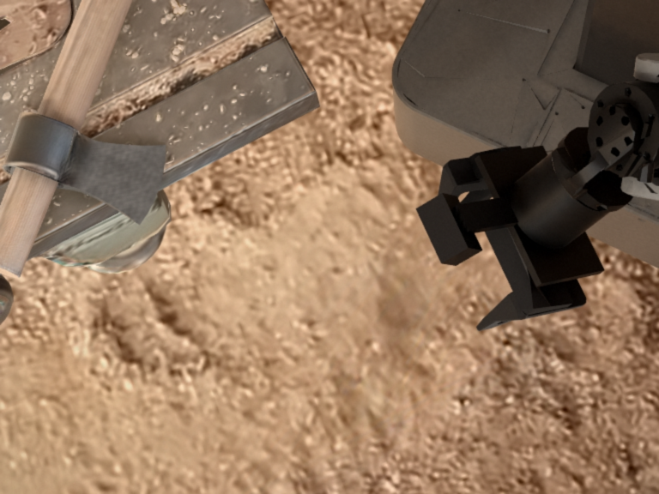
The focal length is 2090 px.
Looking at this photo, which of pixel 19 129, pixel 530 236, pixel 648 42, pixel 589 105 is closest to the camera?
pixel 530 236

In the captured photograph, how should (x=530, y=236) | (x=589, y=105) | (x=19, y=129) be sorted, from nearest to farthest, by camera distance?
1. (x=530, y=236)
2. (x=19, y=129)
3. (x=589, y=105)

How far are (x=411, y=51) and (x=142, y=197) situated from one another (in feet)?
2.499

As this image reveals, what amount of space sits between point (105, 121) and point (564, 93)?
2.614ft

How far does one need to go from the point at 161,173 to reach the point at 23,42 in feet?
0.547

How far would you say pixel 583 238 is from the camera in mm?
1470

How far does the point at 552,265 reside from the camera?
1.439m

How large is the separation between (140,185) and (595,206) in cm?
46.4

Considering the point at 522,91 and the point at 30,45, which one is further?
the point at 522,91

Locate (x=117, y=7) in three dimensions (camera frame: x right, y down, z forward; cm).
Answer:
(-17.6, -19.8, 172.7)

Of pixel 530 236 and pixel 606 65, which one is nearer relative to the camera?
pixel 530 236

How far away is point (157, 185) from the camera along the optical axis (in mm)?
1724

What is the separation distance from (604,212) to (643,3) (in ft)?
2.458

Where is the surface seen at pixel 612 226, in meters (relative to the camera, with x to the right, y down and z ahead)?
(0.333, -0.024, 2.458)

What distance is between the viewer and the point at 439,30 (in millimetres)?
2419

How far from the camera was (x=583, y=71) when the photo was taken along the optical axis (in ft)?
7.858

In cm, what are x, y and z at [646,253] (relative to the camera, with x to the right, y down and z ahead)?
(37.9, 0.8, 249.5)

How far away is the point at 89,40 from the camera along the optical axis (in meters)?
1.716

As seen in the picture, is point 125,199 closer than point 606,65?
Yes

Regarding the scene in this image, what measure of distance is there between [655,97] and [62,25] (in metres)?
0.611

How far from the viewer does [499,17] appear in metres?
2.419

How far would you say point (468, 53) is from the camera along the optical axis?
241.1 centimetres

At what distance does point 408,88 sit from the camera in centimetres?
240.7
